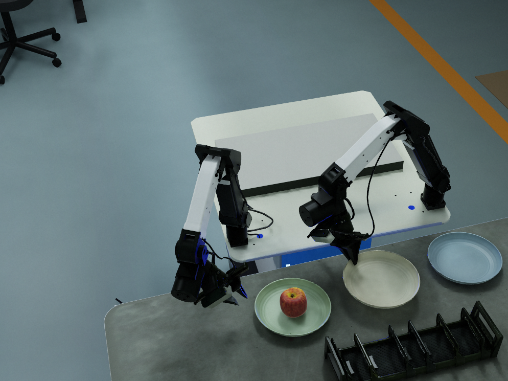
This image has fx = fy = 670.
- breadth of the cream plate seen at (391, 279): 0.20 m
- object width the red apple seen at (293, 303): 0.07 m
